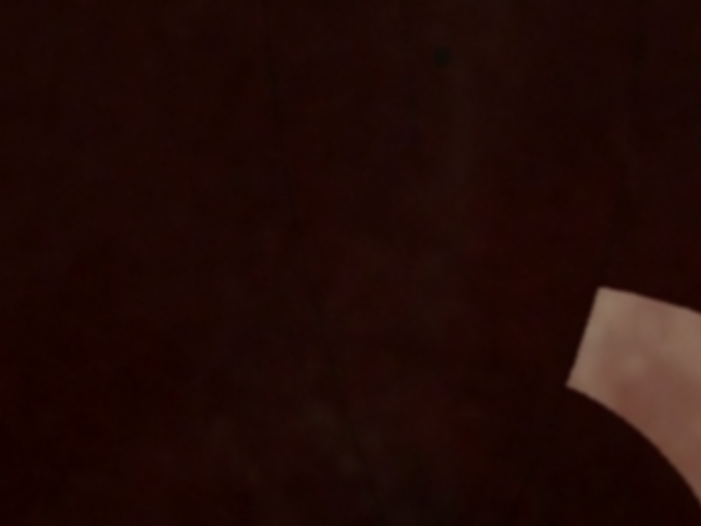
depth of the point at (358, 485)
Use meters.
=> 0.093
Give the depth of the point at (342, 466) relative to the camera. Use meters.
=> 0.095
I'd like the distance from the camera to the point at (283, 277). Use meters.
=> 0.113
Is distance camera to the point at (533, 59) smaller than 0.24 m?
=> yes
Along the viewing direction, how far away is the point at (496, 354) (meters)?
=> 0.099
Give the depth of the point at (634, 45) relative to the camera. Use meters.
=> 0.079
From where this photo was taken, how far away is the point at (192, 204) (meters)?
=> 0.104
What is the Euclidean distance between the point at (192, 204) and the point at (283, 277) (meters)?
=> 0.031
